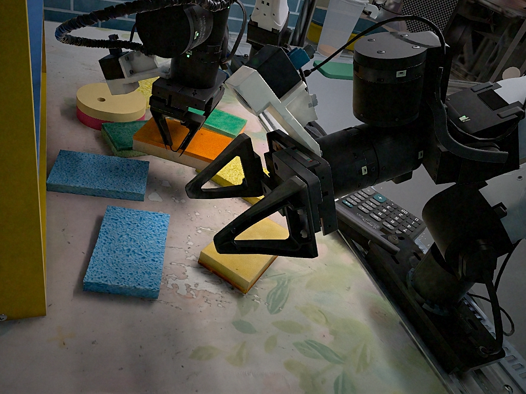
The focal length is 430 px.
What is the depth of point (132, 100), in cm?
69.7
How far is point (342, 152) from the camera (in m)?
0.359
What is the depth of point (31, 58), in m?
0.492
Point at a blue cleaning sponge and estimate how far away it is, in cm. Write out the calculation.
Position in the image: (111, 266)
Edge pixels: (94, 248), (163, 257)
Apparent size = sqrt((163 - 94)^2 + (257 - 248)^2) = 70 px
Actual size: about 7.4 cm
Distance from the camera = focal length * actual size / apparent size = 430 * 7.4 / 70 = 45.5 cm
